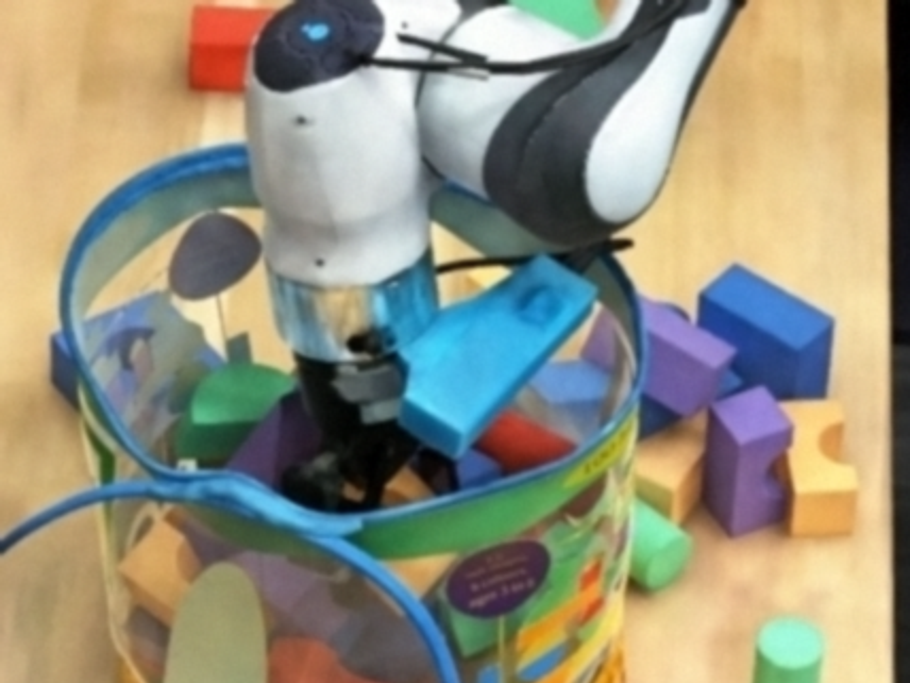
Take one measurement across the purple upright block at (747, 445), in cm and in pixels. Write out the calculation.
True span: about 8.7 cm
Opposite edges: (740, 535), (753, 389)
Apparent span = sqrt((753 - 740)^2 + (535 - 389)^2) = 147 px
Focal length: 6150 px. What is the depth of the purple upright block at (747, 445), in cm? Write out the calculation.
Distance from the camera = focal length * true span / apparent span = 6150 * 8.7 / 147 = 364.0 cm
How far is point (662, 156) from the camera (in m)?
3.125
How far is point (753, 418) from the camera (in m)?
3.522
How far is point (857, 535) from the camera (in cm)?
357.5
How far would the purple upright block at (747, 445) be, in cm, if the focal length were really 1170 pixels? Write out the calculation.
Distance from the camera = focal length * true span / apparent span = 1170 * 8.7 / 147 = 69.2 cm
